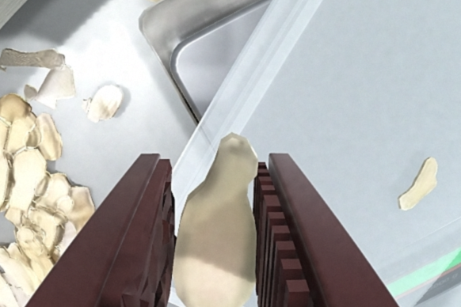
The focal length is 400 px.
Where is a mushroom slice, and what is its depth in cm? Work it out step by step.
Position in the image: (220, 288)
Edges: (179, 225), (255, 227)
Apparent size = sqrt((255 - 179)^2 + (227 - 225)^2) = 76 px
True size ≈ 1.3 cm
Depth = focal length * true size / apparent size = 400 * 1.3 / 76 = 6.8 cm
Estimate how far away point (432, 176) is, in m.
0.156
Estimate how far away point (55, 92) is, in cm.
23.3
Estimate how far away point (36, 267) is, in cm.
28.4
